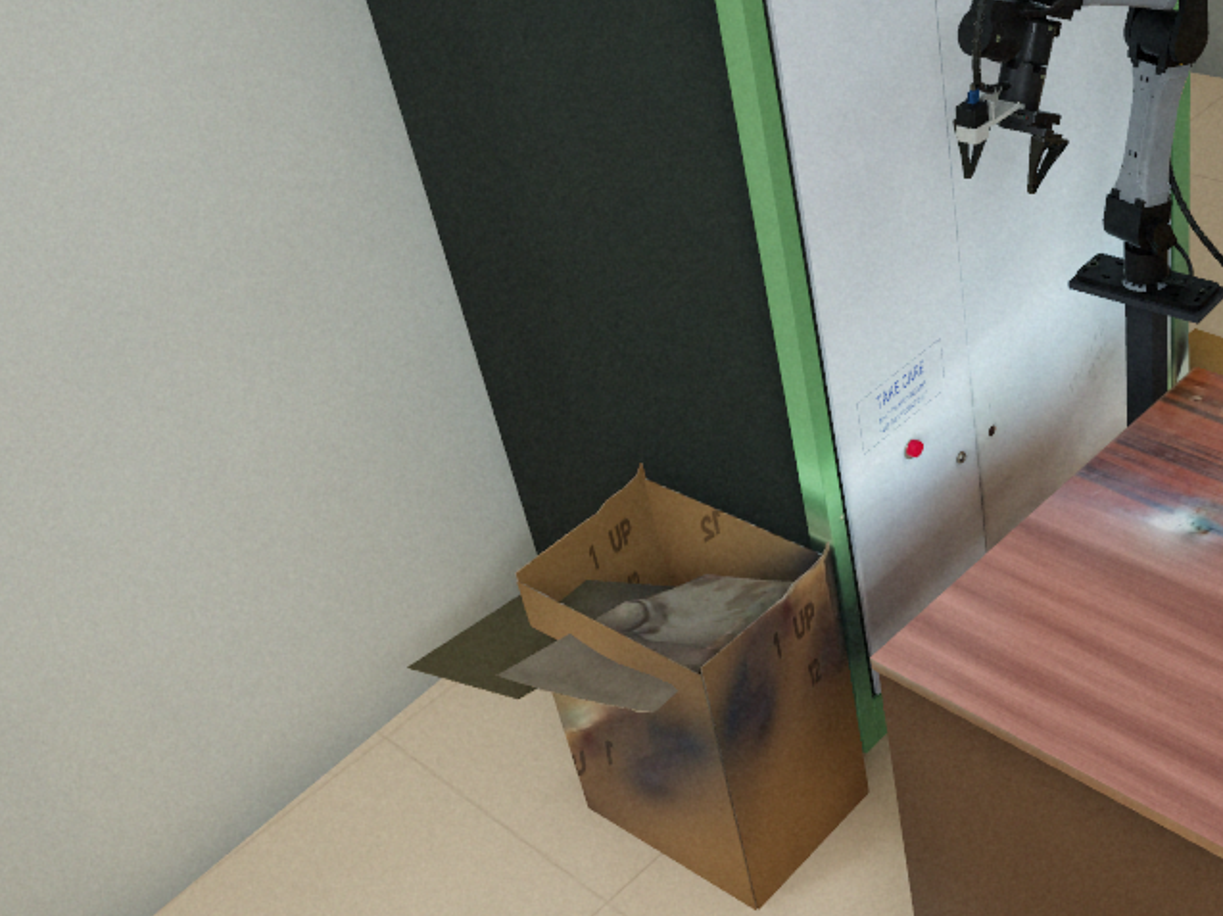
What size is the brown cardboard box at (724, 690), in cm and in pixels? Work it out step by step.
Actual size ≈ 64.9 cm
Endpoints: (562, 537), (852, 810)
Apparent size = √((852 - 562)² + (810 - 537)²) = 398 px
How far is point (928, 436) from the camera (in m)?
2.498
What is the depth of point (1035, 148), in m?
2.031
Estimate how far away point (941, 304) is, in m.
2.409
